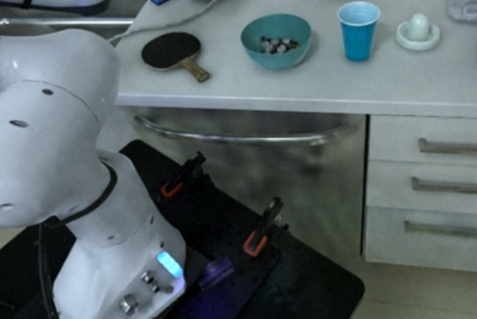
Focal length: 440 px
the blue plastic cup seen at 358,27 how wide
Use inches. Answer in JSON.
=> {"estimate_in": 3.0}
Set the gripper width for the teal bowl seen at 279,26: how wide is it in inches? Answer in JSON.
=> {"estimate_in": 6.6}
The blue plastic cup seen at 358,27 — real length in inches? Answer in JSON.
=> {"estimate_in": 5.4}
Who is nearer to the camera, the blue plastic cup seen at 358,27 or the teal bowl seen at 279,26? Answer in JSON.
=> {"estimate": "blue plastic cup"}
